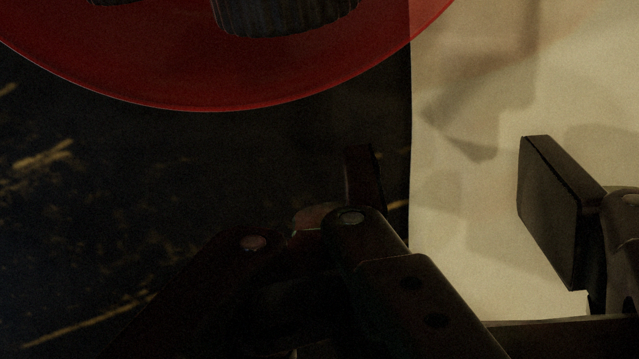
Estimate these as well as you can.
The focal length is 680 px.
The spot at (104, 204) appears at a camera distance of 0.196 metres.
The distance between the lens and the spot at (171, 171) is 0.192 metres.
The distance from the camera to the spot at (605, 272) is 0.127 metres.
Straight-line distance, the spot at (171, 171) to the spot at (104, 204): 0.023 metres.
